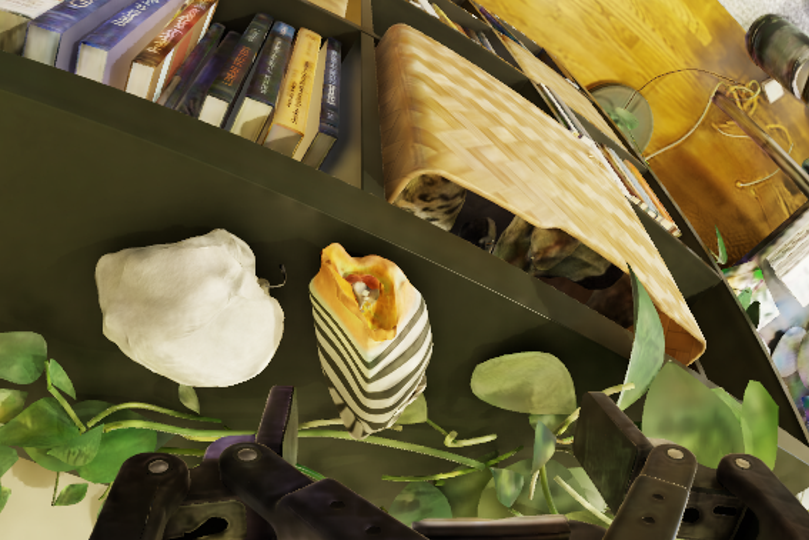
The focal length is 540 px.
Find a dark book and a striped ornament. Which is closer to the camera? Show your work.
Dark book: pixel (254, 102), depth ≈ 35.1 cm
Striped ornament: pixel (395, 342), depth ≈ 25.9 cm
Compare the depths: 25.9 < 35.1
Closer: striped ornament
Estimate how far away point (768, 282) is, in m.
1.252
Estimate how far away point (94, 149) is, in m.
0.221
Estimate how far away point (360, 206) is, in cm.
27.5
